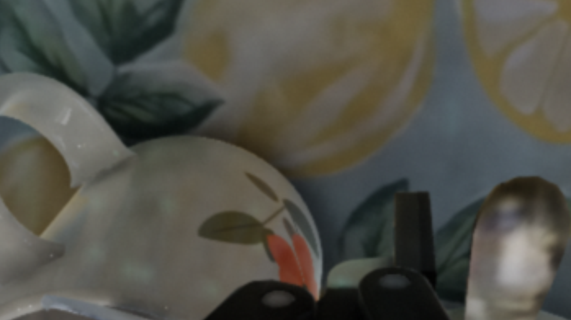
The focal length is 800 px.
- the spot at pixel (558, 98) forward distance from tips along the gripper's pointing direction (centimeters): 7
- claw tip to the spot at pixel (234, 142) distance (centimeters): 10
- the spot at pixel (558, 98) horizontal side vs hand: right
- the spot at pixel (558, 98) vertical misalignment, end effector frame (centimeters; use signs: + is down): -1
